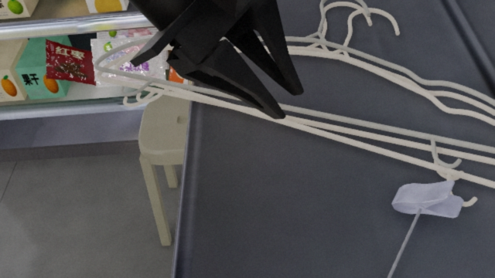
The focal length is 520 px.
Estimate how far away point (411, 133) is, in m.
0.47
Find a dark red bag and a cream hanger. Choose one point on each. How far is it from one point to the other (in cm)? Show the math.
Dark red bag: pixel (63, 69), depth ≈ 173.5 cm
Cream hanger: pixel (357, 122), depth ≈ 48.1 cm
Gap in the image plane ≈ 75.0 cm
Depth gap = 173.5 − 48.1 = 125.4 cm
Straight-line distance = √(gap in the image plane² + depth gap²) = √(75.0² + 125.4²) = 146.1 cm
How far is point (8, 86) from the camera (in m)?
1.80
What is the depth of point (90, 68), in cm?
176.4
